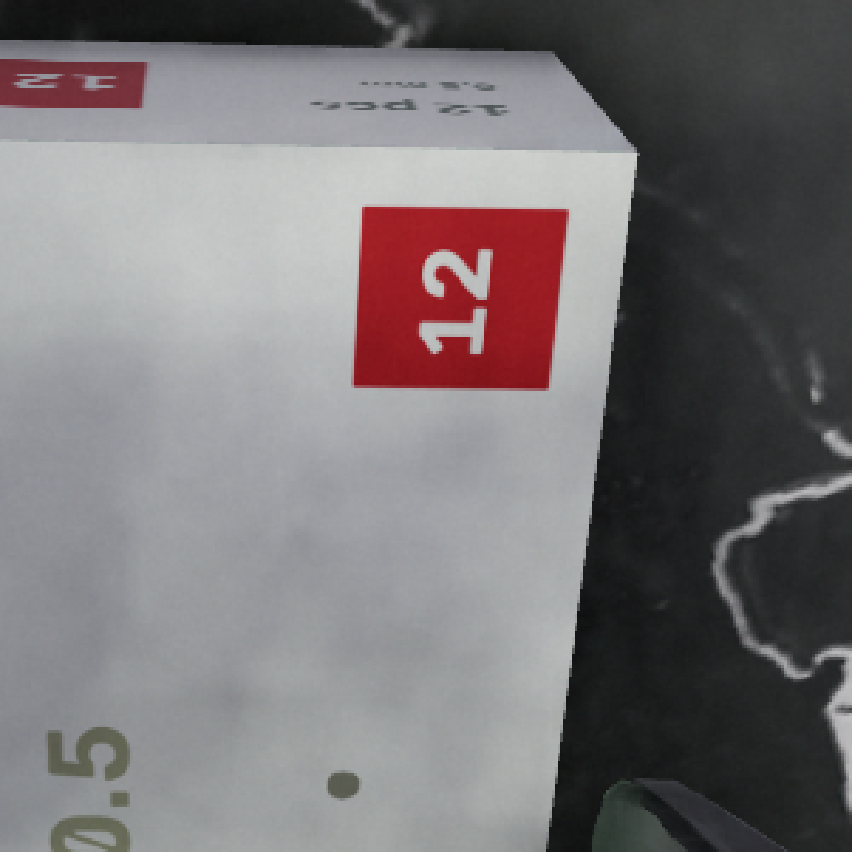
Q1. The surface at <677, 760> sideways from the fingers: how far?
A1. Right: 0.051 meters

Q2. What is the Euclidean distance from the gripper fingertips to the surface at <799, 717>?
A2. ~0.071 meters

Q3. Could you estimate how far the surface at <677, 760> is from the camera?
A3. ~0.178 meters

